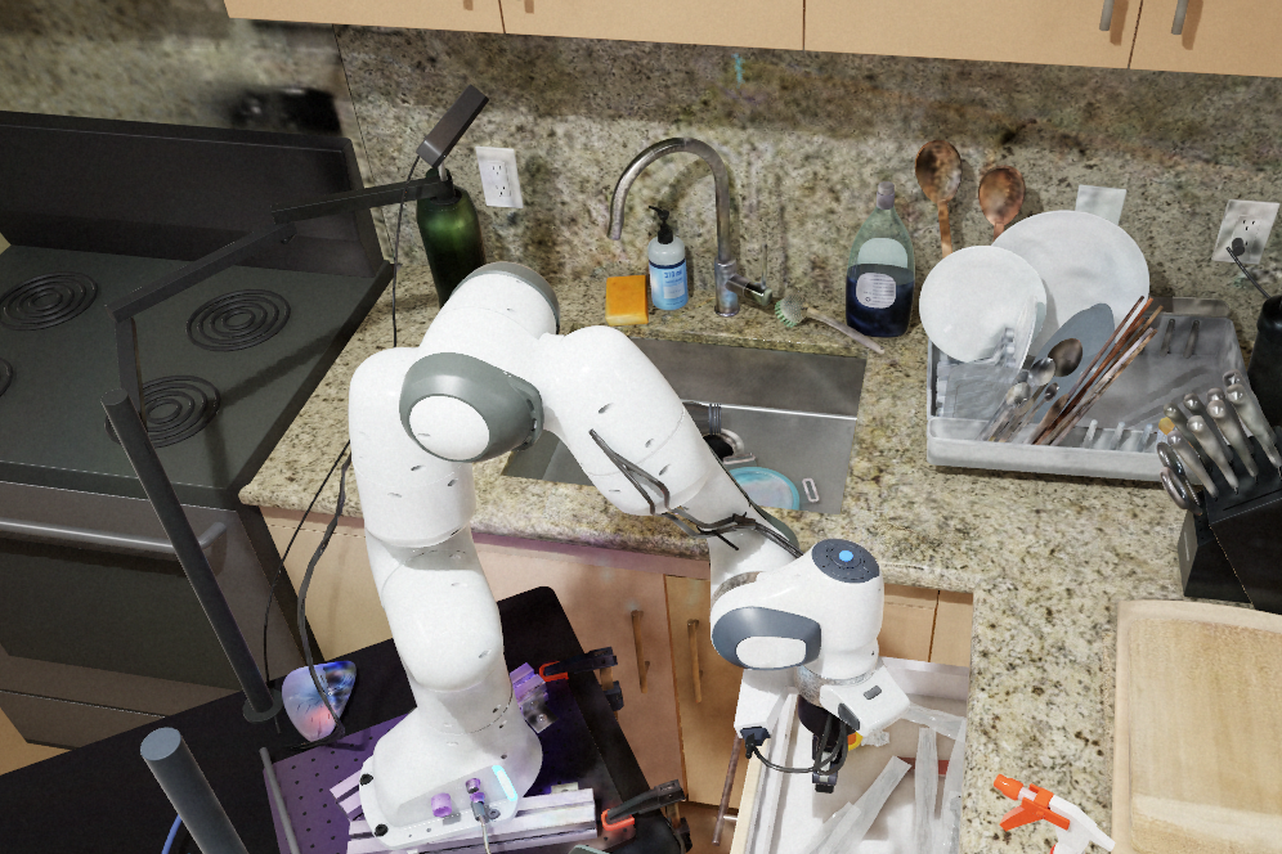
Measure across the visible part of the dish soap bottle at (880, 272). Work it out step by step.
True span: about 11.1 cm
Opposite edges: (846, 272), (915, 272)
Span in the image = 915 - 846 = 69 px
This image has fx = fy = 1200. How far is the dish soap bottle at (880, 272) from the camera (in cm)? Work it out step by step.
Depth = focal length * true span / span in the image = 1200 * 11.1 / 69 = 193.0 cm
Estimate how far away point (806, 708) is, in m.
1.299
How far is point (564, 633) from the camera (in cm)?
174.1
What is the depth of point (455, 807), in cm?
144.1
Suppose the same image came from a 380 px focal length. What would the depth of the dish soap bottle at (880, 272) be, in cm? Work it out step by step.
Depth = focal length * true span / span in the image = 380 * 11.1 / 69 = 61.1 cm
